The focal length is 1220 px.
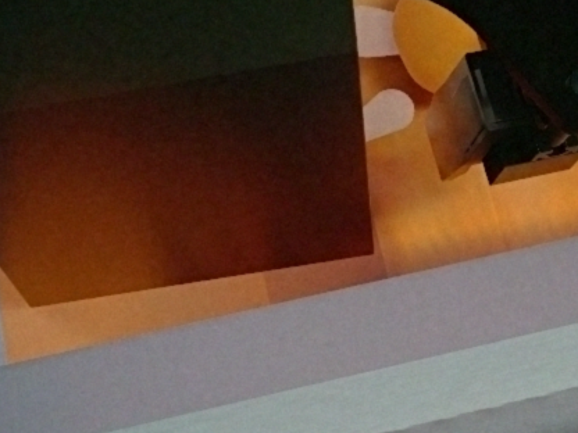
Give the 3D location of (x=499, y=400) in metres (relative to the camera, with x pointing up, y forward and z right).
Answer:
(-0.025, 0.167, 0.029)

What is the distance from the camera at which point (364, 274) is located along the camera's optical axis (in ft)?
0.970

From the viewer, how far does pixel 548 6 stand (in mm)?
216

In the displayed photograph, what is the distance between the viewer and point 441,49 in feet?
0.937

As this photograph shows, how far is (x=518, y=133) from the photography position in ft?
0.751

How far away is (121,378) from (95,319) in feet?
0.604

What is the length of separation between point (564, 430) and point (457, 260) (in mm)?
51

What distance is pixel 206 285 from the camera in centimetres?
29.6

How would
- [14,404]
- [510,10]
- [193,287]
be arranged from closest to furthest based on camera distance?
[14,404], [510,10], [193,287]

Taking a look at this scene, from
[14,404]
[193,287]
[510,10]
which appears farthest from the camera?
[193,287]

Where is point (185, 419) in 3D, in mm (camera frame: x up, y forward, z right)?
(-19, 116, -10)

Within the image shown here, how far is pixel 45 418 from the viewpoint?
11.2cm

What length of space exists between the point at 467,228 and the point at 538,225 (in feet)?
0.058

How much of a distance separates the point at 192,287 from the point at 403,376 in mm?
177

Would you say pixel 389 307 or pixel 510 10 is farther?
pixel 510 10

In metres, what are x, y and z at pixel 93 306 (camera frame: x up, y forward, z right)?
(-0.021, 0.295, -0.046)

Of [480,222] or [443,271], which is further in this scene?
[480,222]

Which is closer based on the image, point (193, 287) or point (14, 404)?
point (14, 404)

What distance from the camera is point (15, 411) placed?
113mm

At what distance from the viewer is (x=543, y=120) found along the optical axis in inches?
8.54

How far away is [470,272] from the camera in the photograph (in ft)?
0.377

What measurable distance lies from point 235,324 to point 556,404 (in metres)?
0.097

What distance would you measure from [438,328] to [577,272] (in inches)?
0.57
